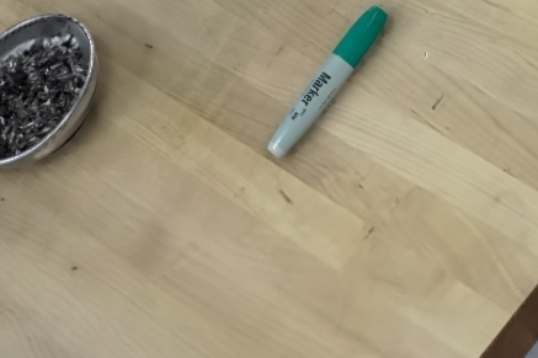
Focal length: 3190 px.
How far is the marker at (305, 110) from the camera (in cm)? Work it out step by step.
Physical span ≈ 8.9 cm
Endpoints: (273, 153), (343, 60)
Span in the image = sqrt((343 - 273)^2 + (153 - 60)^2) = 116 px
Depth = focal length * physical span / span in the image = 3190 * 8.9 / 116 = 244.8 cm
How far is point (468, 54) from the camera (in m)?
2.364
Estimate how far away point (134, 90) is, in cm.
254.8
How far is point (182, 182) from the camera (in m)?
2.454
